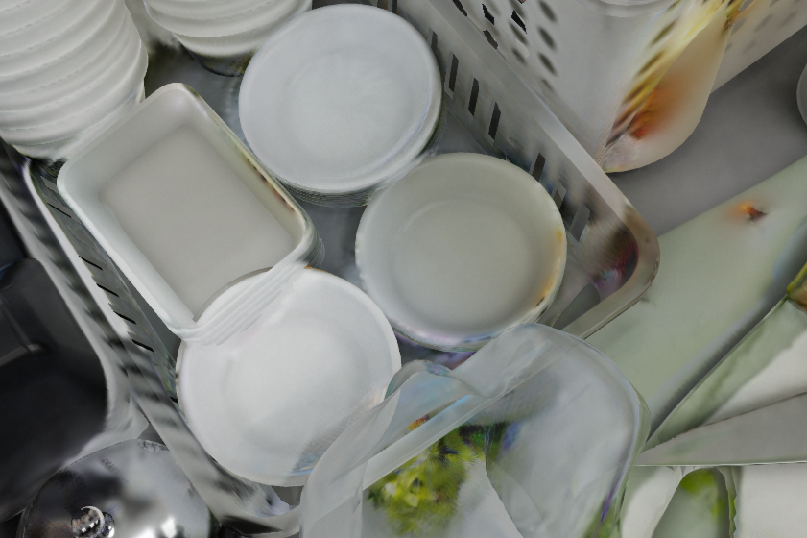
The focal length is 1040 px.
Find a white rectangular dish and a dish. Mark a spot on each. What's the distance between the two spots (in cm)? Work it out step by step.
White rectangular dish: at (180, 174), depth ≈ 38.1 cm
Dish: at (330, 61), depth ≈ 40.3 cm
Offset across the image ≈ 7.0 cm
Depth offset = 40.3 − 38.1 = 2.2 cm
Total distance = √(offset across the image² + depth offset²) = √(7.0² + 2.2²) = 7.3 cm
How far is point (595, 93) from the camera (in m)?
0.325
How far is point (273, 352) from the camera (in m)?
0.367
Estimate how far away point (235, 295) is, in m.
0.359
